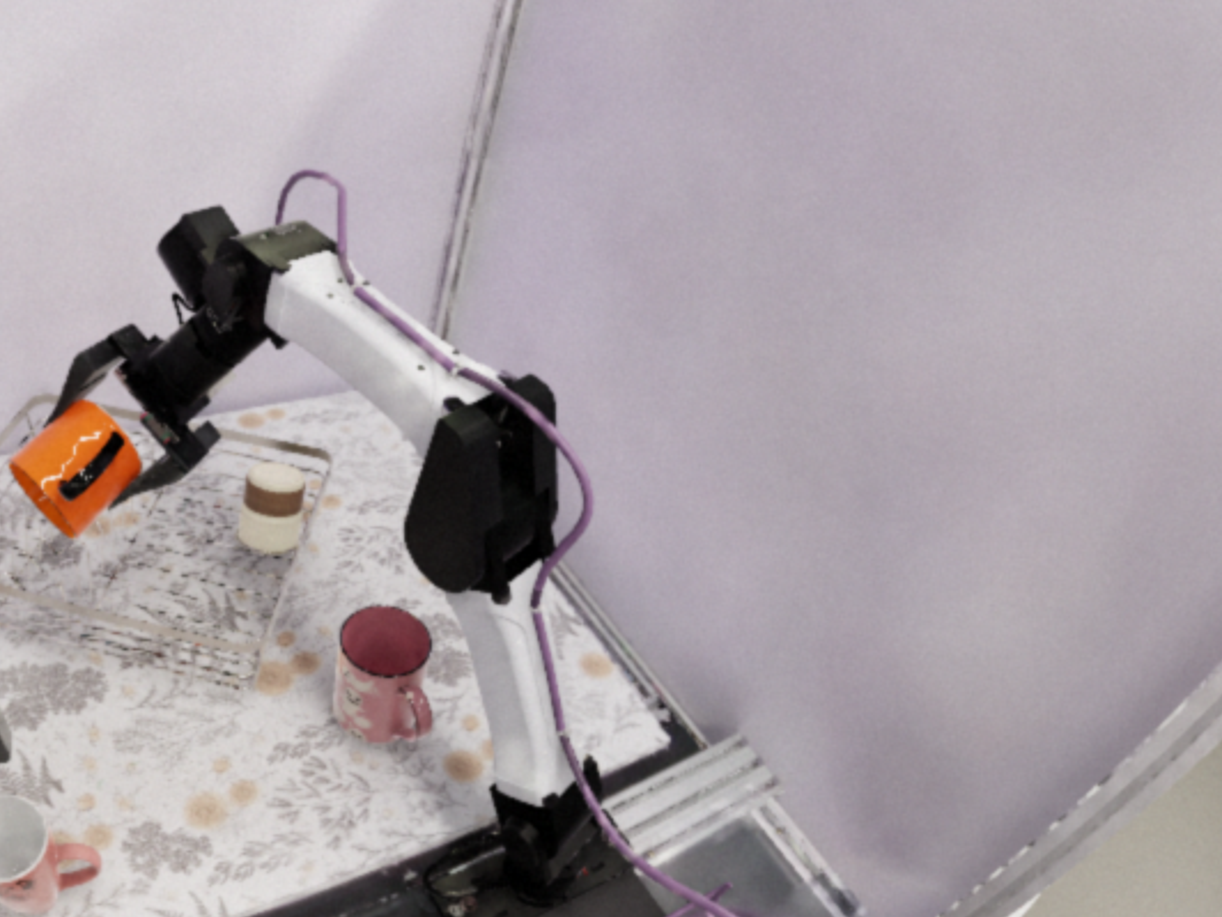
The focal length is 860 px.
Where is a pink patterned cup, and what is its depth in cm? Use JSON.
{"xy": [368, 676], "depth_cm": 76.3}
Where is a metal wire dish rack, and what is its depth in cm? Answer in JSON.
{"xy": [81, 612], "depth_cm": 73.7}
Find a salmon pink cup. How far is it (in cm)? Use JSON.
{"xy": [14, 862], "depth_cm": 63.2}
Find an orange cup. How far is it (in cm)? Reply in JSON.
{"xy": [90, 458], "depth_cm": 61.7}
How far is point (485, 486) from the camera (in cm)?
52.3
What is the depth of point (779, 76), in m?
0.697
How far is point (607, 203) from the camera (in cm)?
93.7
